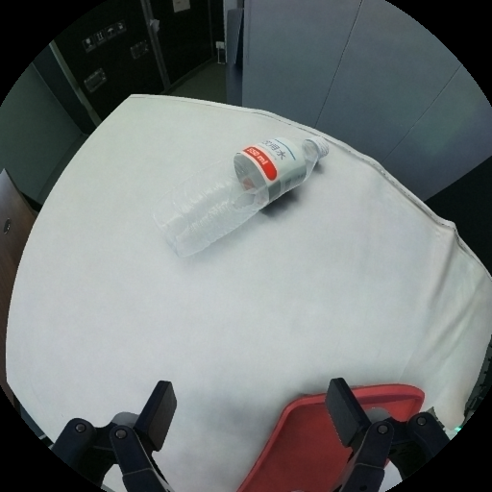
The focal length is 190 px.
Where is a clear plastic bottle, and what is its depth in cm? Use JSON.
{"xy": [203, 206], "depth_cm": 16.0}
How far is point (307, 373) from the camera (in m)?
0.183
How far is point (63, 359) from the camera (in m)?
0.165
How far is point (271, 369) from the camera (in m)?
0.184
